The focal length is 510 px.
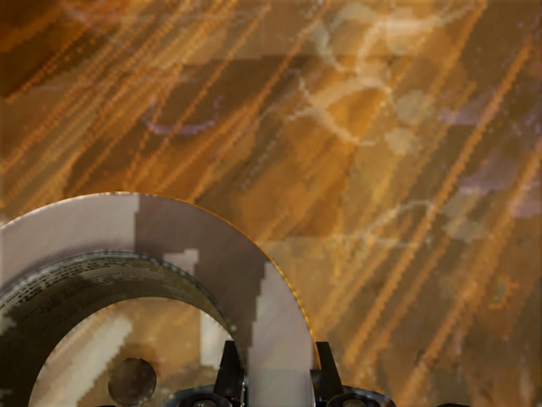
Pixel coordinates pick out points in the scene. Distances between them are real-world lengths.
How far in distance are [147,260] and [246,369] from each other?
4.1cm

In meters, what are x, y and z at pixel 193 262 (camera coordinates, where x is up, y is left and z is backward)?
(-0.016, 0.022, -0.144)

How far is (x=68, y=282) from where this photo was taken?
0.511 feet

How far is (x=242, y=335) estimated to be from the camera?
13.5 cm

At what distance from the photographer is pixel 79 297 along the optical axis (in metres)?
0.169

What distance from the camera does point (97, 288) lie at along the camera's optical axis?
0.553 feet

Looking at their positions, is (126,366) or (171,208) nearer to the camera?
(171,208)

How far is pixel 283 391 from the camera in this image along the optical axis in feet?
0.424

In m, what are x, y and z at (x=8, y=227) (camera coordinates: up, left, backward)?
(-0.007, 0.076, -0.149)

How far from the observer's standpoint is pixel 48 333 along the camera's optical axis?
0.568 feet

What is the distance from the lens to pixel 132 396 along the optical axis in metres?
0.203

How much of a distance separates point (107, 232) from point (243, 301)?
44mm

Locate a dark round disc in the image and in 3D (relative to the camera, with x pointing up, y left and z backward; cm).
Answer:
[130, 379], at (-7.0, 5.6, -20.5)

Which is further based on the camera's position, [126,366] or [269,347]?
[126,366]

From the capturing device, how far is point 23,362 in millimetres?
167

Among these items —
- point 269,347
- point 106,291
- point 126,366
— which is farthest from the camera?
point 126,366

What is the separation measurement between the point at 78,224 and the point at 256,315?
58 mm
